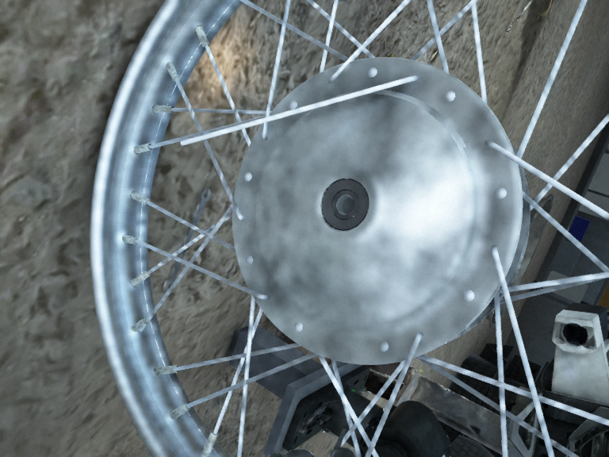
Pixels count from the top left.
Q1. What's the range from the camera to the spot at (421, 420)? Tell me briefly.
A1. The spot at (421, 420) sits 0.631 m from the camera.

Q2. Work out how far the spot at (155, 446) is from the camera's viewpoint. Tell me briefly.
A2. The scene depth at the spot at (155, 446) is 0.384 m.

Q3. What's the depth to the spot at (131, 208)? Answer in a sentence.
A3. From the look of it, the spot at (131, 208) is 0.461 m from the camera.

